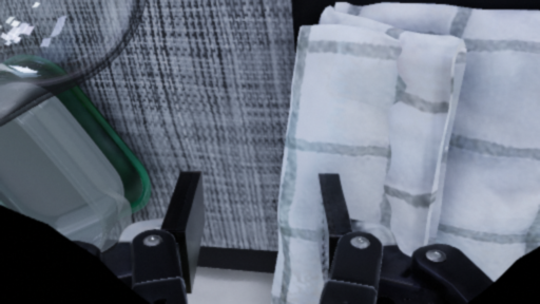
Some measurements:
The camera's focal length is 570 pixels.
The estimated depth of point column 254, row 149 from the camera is 10.1 in.
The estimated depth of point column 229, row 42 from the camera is 9.1 in.
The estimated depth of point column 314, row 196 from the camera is 8.4 in.
